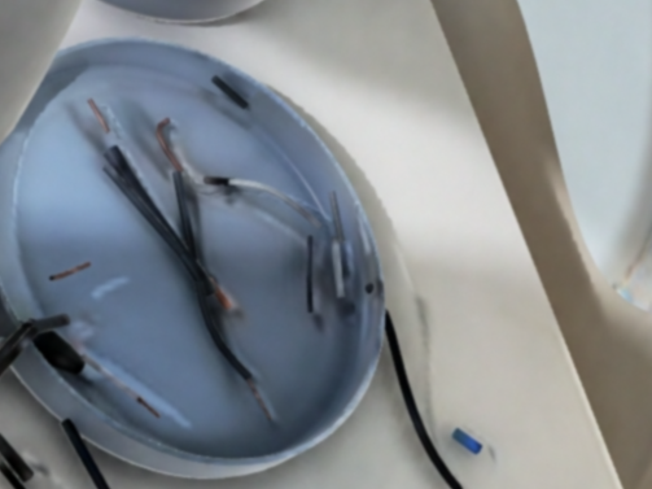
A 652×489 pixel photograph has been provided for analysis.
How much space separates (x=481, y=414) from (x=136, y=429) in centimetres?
12.8

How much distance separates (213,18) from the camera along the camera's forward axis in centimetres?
107.8

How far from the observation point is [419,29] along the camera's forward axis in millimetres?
1134

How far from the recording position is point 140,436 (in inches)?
38.58

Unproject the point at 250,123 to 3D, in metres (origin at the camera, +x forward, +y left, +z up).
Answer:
(1.070, 0.023, 0.037)

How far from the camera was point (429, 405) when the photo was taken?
3.500 feet

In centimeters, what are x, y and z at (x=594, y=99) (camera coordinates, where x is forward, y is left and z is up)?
(113.1, -8.7, 4.7)

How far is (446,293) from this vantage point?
1090mm

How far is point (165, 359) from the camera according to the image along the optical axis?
3.330 ft

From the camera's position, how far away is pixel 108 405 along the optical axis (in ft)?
3.270

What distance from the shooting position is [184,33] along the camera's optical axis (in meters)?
1.077

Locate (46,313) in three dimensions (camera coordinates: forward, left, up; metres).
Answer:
(0.999, 0.080, -0.020)

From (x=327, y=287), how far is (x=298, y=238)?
0.69 inches

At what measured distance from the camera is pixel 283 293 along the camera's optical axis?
1050 mm

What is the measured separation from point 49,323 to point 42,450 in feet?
0.118
